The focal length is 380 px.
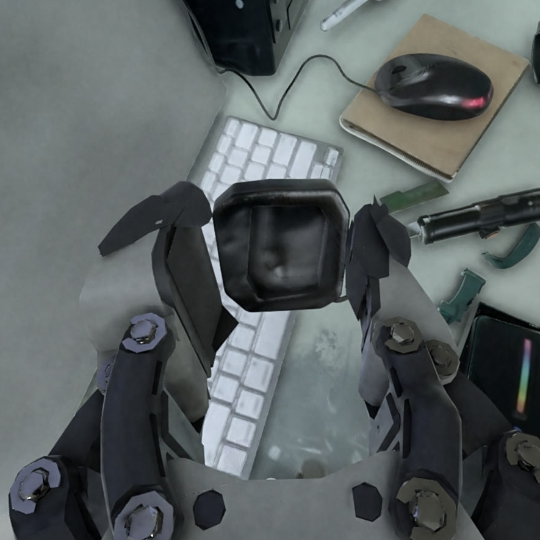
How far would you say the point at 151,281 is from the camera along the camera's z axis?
83 mm

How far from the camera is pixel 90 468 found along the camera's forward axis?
8.5 cm

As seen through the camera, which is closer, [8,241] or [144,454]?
[144,454]

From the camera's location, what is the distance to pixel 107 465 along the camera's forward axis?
64 millimetres

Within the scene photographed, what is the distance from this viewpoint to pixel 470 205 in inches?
11.88

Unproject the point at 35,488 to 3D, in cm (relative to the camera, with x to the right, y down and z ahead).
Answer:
(-4.3, 4.0, 7.4)

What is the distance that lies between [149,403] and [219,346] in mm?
55

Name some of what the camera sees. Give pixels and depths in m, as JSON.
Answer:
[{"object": "black flashlight", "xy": [521, 204], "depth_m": 0.293}, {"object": "short green watch strap", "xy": [528, 245], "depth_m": 0.304}, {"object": "black open casing", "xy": [286, 257], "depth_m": 0.130}, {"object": "black mouse", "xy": [437, 74], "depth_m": 0.317}]

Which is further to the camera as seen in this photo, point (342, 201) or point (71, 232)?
point (71, 232)

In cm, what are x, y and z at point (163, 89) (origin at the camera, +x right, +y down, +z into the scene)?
(-8.5, -14.6, 30.8)

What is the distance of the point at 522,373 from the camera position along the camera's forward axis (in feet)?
0.860

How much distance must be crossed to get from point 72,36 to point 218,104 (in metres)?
0.147

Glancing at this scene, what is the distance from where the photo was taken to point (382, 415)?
3.28 inches

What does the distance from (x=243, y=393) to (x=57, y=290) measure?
147 mm

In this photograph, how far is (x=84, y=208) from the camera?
26.9cm

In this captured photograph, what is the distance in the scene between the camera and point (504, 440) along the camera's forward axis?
0.076 meters

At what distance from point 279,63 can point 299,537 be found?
407 millimetres

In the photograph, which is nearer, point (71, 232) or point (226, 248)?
point (226, 248)
